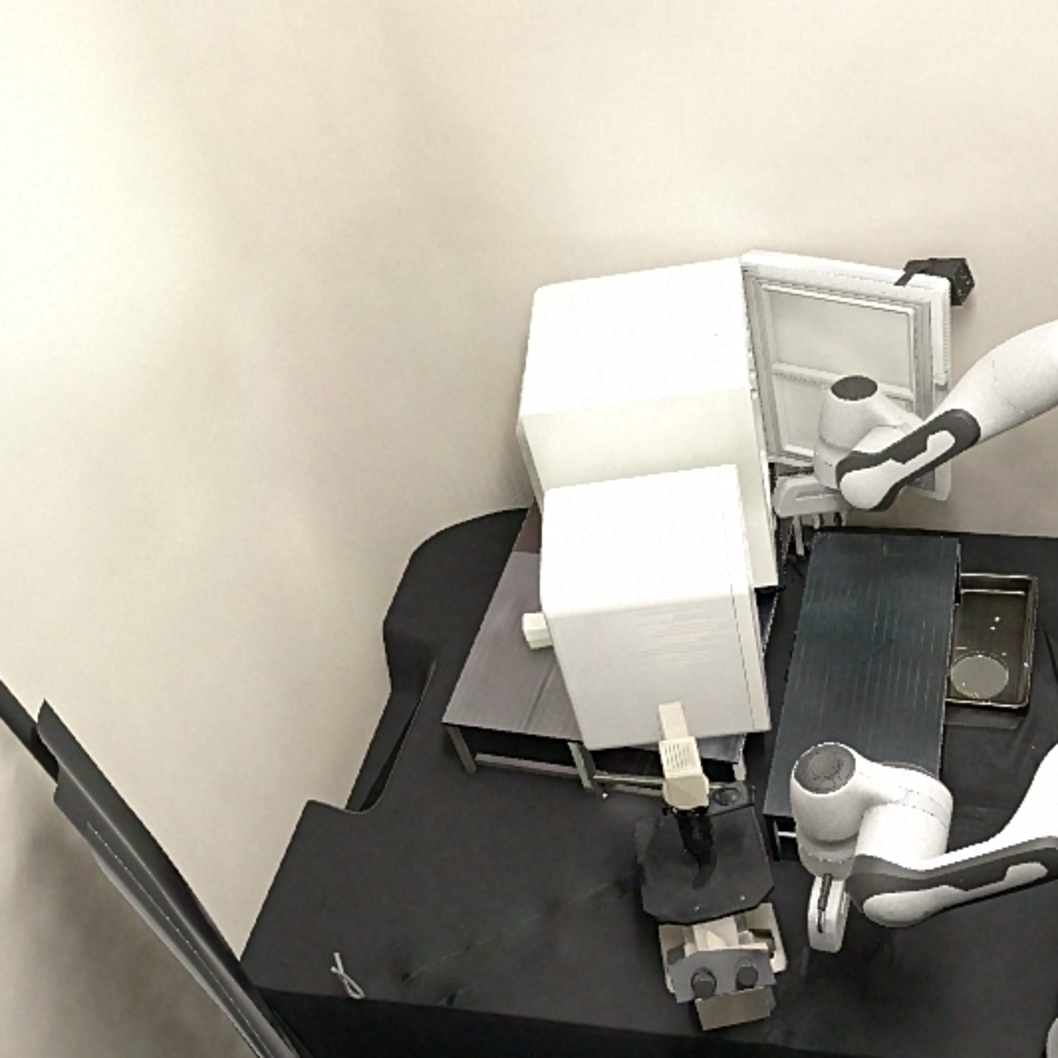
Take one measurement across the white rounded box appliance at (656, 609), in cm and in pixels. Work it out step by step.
Actual span ≈ 29.7 cm
Edge pixels: (546, 625), (756, 596)
Apparent span = √((756 − 546)² + (625 − 596)²) = 212 px
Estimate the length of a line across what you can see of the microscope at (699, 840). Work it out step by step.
Actual span ≈ 47.5 cm
Edge pixels: (677, 703), (729, 1024)
Apparent span = √((729 − 677)² + (1024 − 703)²) = 325 px
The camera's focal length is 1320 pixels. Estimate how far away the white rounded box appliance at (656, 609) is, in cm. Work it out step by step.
Depth = focal length × actual span / apparent span = 1320 × 29.7 / 212 = 184.9 cm
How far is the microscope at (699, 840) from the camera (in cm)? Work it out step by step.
Depth = focal length × actual span / apparent span = 1320 × 47.5 / 325 = 192.9 cm
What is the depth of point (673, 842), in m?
1.927
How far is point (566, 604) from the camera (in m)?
1.837
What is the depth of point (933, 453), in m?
1.836
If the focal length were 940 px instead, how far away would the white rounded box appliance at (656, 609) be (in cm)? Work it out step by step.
Depth = focal length × actual span / apparent span = 940 × 29.7 / 212 = 131.7 cm
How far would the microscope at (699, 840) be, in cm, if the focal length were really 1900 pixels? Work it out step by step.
Depth = focal length × actual span / apparent span = 1900 × 47.5 / 325 = 277.7 cm
